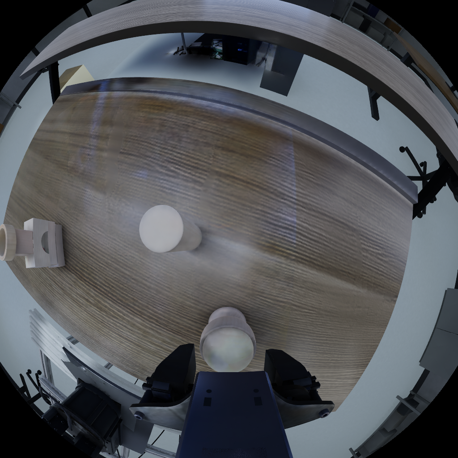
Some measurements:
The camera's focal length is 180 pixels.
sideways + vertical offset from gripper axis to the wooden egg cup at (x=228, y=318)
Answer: 1 mm to the left / 21 mm up.
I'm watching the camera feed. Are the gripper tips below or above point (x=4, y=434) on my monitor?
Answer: Above.
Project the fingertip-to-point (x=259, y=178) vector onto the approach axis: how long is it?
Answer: 79 mm.
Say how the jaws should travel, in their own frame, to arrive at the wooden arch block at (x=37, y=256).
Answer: 239 mm to the left / 63 mm up / 17 mm forward.
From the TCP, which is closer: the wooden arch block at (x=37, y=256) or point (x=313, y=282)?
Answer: Point (x=313, y=282).
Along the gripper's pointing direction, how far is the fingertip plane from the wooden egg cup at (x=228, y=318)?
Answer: 29 mm.
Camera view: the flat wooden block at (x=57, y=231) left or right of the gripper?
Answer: Left.
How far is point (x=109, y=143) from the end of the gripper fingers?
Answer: 297 mm.
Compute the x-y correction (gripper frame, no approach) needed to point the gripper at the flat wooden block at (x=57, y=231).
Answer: 248 mm to the left / 98 mm up.
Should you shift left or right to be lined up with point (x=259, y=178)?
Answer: Right.
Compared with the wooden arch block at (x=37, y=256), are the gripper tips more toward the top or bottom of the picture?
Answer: Bottom.
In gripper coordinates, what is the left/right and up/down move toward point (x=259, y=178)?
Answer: 34 mm to the right / 161 mm up.
